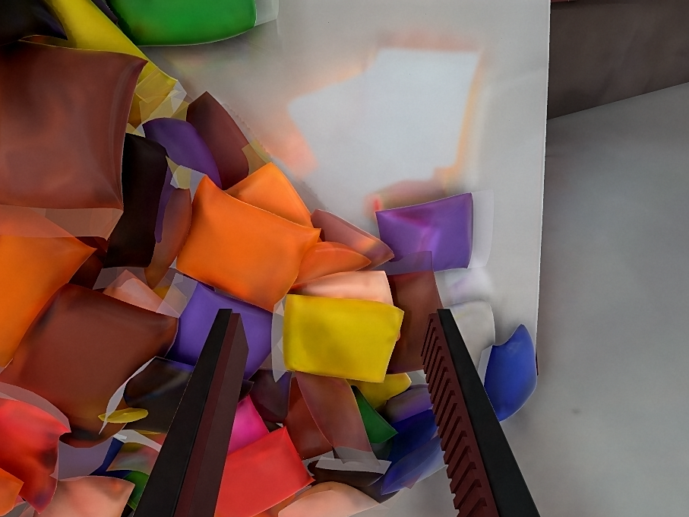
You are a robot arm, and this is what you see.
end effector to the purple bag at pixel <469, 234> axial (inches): 3.3
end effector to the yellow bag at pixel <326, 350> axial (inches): 1.1
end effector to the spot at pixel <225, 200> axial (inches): 2.0
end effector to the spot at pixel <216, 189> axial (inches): 2.1
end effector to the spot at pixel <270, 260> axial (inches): 1.7
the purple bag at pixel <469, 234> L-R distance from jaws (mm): right 79
